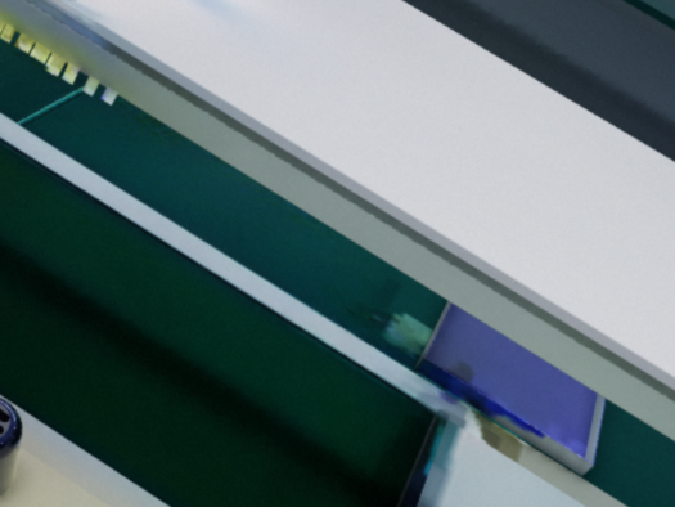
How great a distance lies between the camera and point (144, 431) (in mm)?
977

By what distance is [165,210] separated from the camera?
1288 millimetres

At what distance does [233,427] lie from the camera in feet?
3.409

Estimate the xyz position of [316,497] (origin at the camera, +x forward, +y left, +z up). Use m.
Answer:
(1.015, 0.025, -0.290)

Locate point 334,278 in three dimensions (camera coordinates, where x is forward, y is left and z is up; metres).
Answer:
(1.341, 0.005, -0.040)

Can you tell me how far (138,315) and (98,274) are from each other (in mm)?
83

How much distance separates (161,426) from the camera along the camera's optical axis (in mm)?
993

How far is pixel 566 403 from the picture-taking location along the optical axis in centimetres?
134.8

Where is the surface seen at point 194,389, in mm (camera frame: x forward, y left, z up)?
(1058, 177, -169)

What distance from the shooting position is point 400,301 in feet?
4.489

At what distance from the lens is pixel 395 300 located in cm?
136.5

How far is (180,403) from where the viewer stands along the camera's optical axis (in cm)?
103.2

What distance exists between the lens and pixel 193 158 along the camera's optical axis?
1.419 m
